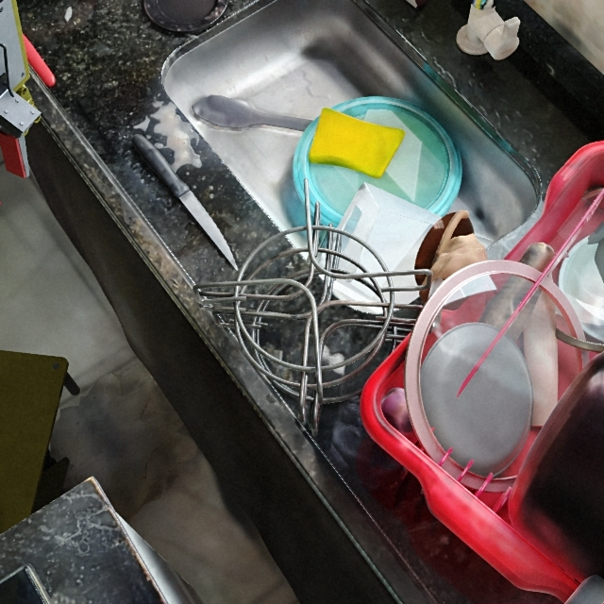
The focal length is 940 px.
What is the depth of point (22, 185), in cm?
219.6
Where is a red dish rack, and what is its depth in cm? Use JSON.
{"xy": [490, 516], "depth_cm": 82.8}
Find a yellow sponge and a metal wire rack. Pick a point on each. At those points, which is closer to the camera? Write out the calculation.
Yellow sponge: at (346, 134), depth ≈ 121.6 cm
Metal wire rack: at (303, 383), depth ≈ 87.0 cm
Comparison: 87.0 < 121.6
Closer: metal wire rack
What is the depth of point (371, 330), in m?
1.03
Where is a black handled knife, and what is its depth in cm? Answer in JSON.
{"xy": [146, 146], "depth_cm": 112.7}
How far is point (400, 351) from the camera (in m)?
0.89
